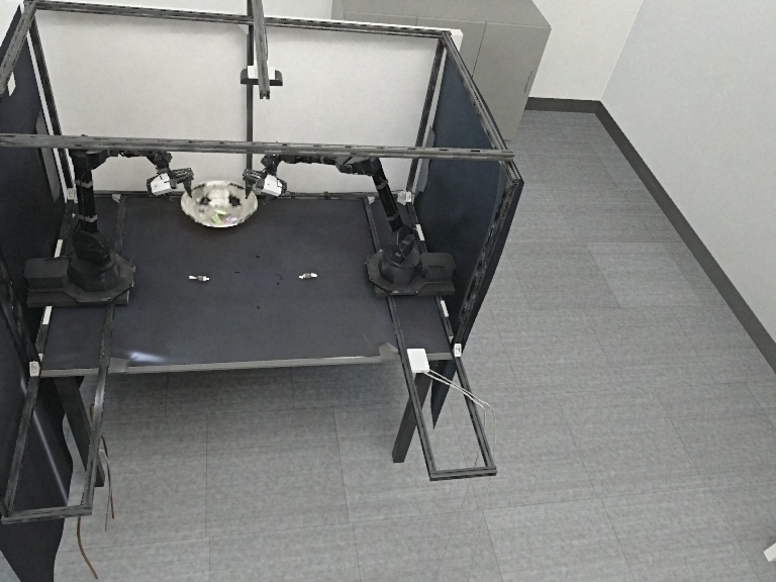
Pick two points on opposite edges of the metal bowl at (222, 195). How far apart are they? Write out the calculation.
True size ~ 25.1 cm
Opposite edges: (181, 205), (257, 205)
Size in the image = 257 - 181 = 76 px
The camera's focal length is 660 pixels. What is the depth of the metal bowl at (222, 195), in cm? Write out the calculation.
Distance = focal length * true size / size in the image = 660 * 25.1 / 76 = 218.0 cm
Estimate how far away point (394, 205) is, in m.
2.073
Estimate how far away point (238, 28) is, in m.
1.984
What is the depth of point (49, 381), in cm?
232.4
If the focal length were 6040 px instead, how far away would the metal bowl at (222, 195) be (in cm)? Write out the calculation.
Distance = focal length * true size / size in the image = 6040 * 25.1 / 76 = 1994.8 cm
